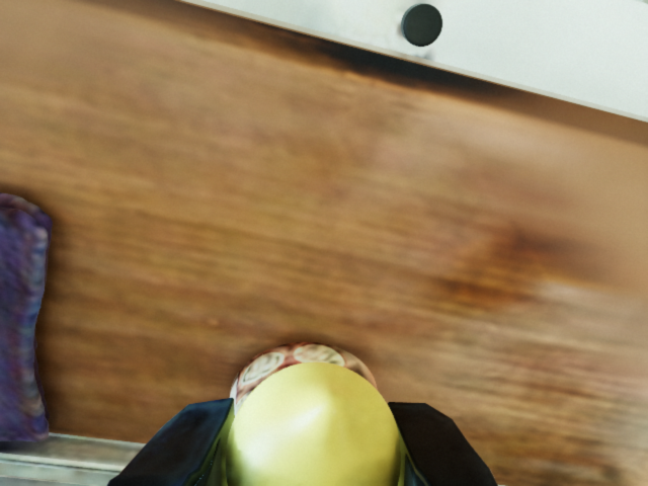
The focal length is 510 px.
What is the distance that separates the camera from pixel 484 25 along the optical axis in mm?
172

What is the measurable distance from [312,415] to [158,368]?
0.130 m

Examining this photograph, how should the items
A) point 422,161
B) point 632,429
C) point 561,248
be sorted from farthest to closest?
point 632,429 → point 561,248 → point 422,161

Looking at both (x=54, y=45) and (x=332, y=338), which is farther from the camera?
(x=332, y=338)

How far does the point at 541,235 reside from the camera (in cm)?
18.9

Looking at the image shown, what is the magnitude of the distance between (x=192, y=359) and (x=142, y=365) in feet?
0.068

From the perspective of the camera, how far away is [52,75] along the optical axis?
152mm

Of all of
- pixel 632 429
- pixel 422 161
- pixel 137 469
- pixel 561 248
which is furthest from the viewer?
pixel 632 429

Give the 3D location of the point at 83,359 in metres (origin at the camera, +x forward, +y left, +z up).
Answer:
(0.203, 0.096, -0.047)

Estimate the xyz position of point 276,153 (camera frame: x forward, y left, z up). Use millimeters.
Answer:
(168, 16, 30)

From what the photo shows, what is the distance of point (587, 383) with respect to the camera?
0.227 m

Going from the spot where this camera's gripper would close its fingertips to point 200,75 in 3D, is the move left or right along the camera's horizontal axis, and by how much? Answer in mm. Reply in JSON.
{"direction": "left", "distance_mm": 35}

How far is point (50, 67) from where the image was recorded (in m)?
0.151

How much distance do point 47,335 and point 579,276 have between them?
0.687 ft

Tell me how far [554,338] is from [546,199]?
0.066m

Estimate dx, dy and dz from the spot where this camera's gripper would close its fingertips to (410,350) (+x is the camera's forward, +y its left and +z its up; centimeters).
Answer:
(8.2, -3.9, 0.6)

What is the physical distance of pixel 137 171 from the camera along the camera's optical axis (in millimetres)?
168

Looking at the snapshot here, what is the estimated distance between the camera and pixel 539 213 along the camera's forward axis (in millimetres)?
185

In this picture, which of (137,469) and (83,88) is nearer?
(137,469)

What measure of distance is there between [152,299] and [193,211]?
4.1 centimetres

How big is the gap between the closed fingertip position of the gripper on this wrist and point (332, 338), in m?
0.078

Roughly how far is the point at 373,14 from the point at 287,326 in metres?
0.118

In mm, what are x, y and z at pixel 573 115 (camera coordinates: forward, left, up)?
(169, -83, 42)

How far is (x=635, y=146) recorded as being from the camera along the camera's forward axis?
6.89 inches

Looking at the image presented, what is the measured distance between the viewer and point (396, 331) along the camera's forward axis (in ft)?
0.677

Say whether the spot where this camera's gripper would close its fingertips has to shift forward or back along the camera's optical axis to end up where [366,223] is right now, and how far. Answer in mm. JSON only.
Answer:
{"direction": "forward", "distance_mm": 53}
